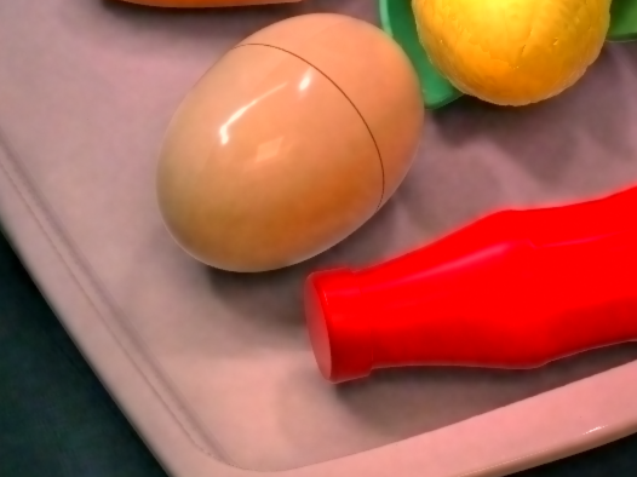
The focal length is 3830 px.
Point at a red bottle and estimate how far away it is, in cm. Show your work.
Location: (468, 279)
Edge pixels: (519, 210), (549, 361)
Apparent size = sqrt((549 - 519)**2 + (361 - 210)**2) = 154 px
Real size ~ 2.9 cm
Depth = focal length * real size / apparent size = 3830 * 2.9 / 154 = 72.1 cm
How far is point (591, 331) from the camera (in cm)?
70.8
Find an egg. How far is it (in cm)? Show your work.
Location: (365, 65)
Edge pixels: (290, 18), (413, 159)
Apparent size = sqrt((413 - 290)**2 + (159 - 18)**2) = 187 px
Real size ~ 3.6 cm
Depth = focal length * real size / apparent size = 3830 * 3.6 / 187 = 73.7 cm
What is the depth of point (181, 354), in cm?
72.2
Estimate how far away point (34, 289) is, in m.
0.738
